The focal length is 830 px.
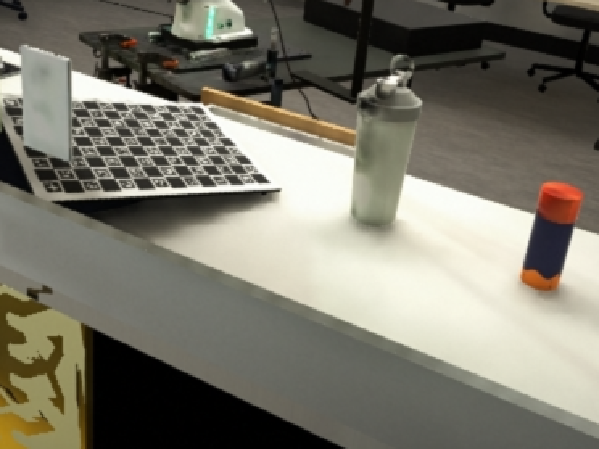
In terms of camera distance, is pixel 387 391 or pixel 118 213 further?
pixel 118 213

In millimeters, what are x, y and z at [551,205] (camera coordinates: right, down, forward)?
(319, -24, 1047)

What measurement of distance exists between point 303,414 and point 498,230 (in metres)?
0.532

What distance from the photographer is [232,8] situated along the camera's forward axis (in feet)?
7.214

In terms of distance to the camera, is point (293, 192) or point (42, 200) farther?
point (293, 192)

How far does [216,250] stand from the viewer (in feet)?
3.628

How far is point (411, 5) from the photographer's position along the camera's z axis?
8.968ft

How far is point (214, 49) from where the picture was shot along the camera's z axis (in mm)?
2176

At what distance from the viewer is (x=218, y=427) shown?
937 millimetres

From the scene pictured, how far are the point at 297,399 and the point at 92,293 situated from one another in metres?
0.274

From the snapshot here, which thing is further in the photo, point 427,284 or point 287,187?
point 287,187

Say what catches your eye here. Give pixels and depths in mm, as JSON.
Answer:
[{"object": "grey shaker bottle", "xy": [372, 192], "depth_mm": 1186}, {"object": "orange navy cylindrical container", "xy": [548, 275], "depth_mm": 1086}]

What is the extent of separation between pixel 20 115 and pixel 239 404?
55.7cm

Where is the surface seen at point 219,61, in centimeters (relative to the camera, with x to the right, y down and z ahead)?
(-20.8, -42.5, 216.4)

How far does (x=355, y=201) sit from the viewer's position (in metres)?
1.212

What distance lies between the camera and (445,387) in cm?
74.3

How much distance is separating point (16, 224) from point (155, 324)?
0.214 meters

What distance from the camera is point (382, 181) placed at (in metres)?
1.175
